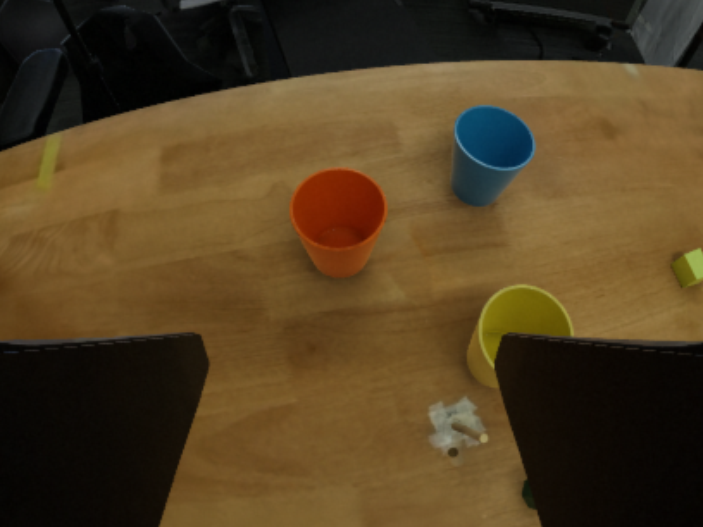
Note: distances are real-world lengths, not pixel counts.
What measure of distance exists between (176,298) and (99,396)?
1.234 feet

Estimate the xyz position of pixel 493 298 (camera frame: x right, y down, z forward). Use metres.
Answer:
(0.105, 0.026, 0.330)

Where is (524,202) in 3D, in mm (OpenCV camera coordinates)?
(183, -66, 463)

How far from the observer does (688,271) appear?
40.9cm

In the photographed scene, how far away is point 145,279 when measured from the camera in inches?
16.69

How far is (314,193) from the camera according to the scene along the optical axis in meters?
0.39

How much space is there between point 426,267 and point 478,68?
29.8 cm

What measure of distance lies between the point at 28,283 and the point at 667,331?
0.69 metres

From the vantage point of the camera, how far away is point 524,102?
52.4 cm

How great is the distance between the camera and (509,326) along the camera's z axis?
388mm

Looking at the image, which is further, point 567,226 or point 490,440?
point 567,226

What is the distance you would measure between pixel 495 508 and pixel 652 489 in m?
0.35

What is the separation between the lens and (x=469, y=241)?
44.2 cm

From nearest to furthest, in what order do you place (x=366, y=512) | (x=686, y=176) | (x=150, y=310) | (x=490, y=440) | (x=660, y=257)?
(x=366, y=512), (x=490, y=440), (x=150, y=310), (x=660, y=257), (x=686, y=176)

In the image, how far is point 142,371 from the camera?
0.08m

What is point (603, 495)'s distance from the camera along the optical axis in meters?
0.06

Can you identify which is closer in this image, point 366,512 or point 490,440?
point 366,512
